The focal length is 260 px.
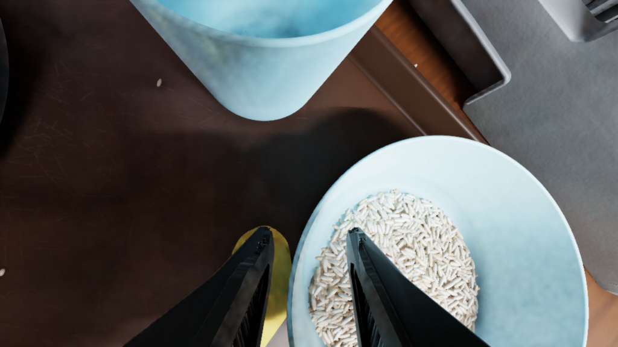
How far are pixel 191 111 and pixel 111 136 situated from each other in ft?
0.123

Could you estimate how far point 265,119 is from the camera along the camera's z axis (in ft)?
0.409

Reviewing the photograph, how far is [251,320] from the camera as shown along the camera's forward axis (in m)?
0.078

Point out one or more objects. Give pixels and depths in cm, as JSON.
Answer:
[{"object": "light blue bowl", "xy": [526, 284], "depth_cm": 11.9}]

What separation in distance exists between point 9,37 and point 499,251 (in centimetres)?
25.4

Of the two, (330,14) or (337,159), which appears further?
(337,159)

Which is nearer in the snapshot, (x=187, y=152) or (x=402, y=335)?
(x=402, y=335)

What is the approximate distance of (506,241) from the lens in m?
0.126

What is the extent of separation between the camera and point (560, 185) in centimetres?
14.3

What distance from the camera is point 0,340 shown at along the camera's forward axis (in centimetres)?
10.6

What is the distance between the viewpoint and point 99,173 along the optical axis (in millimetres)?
118

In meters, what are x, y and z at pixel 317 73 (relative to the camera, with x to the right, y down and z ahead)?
(0.003, -0.029, 0.075)

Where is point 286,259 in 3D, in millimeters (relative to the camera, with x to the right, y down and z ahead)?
(-11, 42, 127)

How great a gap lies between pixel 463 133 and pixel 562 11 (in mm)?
59

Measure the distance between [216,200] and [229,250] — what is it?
0.025 m

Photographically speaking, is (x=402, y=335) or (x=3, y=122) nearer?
(x=402, y=335)

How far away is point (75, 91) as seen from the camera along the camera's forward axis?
4.73 inches

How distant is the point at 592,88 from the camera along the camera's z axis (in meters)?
0.107
